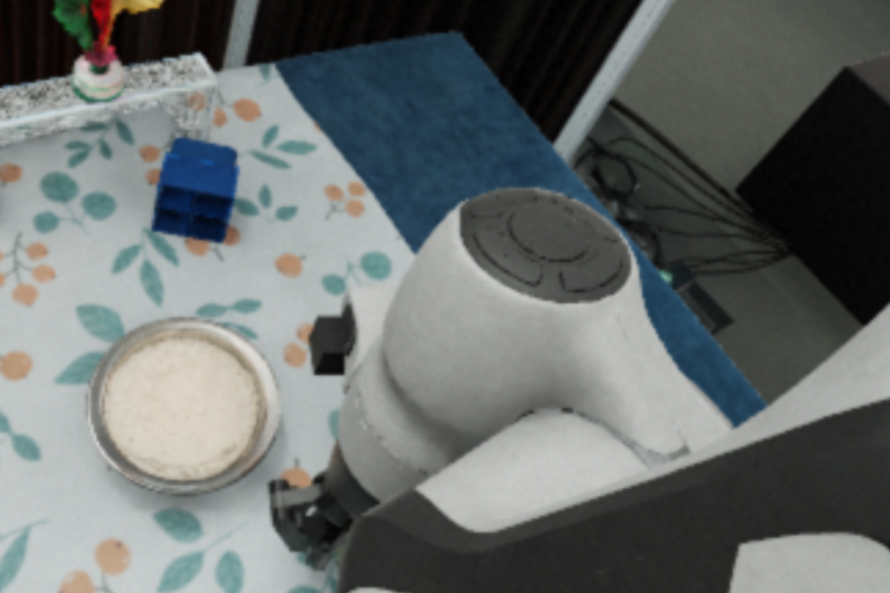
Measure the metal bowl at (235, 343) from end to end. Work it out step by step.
Actual span: about 13.5 cm
Endpoints: (86, 406), (280, 406)
Span in the image = 280 - 86 = 194 px
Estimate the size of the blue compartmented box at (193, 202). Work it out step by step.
Actual span: about 8.4 cm
Endpoints: (187, 237), (206, 140)
Span in the image = sqrt((206 - 187)^2 + (237 - 140)^2) = 99 px
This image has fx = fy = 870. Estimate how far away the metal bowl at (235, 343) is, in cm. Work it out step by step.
Distance = focal length * actual span / span in the image = 870 * 13.5 / 194 = 60.5 cm
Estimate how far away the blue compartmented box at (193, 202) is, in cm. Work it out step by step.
Distance = focal length * actual span / span in the image = 870 * 8.4 / 99 = 73.8 cm
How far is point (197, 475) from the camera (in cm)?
59.5
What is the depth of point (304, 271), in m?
0.76
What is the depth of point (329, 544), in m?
0.53
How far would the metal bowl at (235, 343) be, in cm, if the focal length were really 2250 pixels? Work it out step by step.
Distance = focal length * actual span / span in the image = 2250 * 13.5 / 194 = 156.6 cm
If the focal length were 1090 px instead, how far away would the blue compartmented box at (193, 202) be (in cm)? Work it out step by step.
Distance = focal length * actual span / span in the image = 1090 * 8.4 / 99 = 92.5 cm
